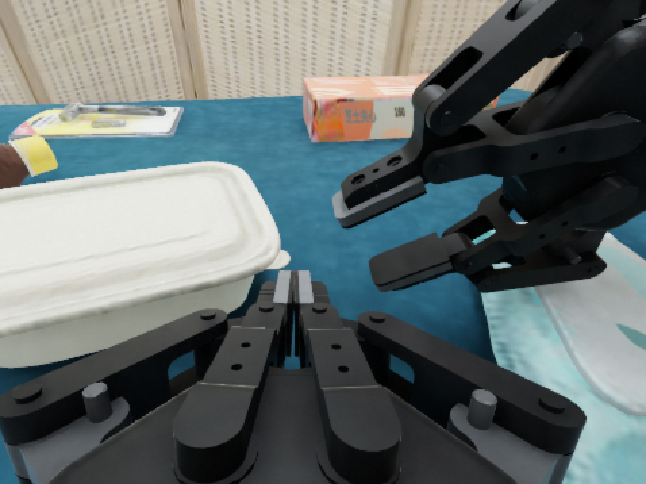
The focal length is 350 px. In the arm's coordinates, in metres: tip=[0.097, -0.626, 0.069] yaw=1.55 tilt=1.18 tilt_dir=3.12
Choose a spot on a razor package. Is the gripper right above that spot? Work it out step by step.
Razor package: at (127, 126)
Spot straight below the gripper: (293, 366)
Gap right in the image ≈ -0.218 m
Gap up in the image ≈ 0.340 m
Image right, in the arm's axes = (cos(yaw), sin(yaw)) = (cos(1.55), sin(1.55)) = (0.021, 1.000)
Image up, in the arm's axes = (-sin(yaw), cos(yaw)) = (-1.000, 0.021)
Move = gap right × image right + gap up × image up = -0.218 × (0.021, 1.000) + 0.340 × (-1.000, 0.021) = (-0.345, -0.211) m
Target = tip + move = (0.097, -0.626) + (-0.345, -0.211) = (-0.248, -0.837) m
Distance to move = √((-0.345)² + (-0.211)²) = 0.404 m
Lined up (within 0.02 m)? 0.404 ≥ 0.02, so no
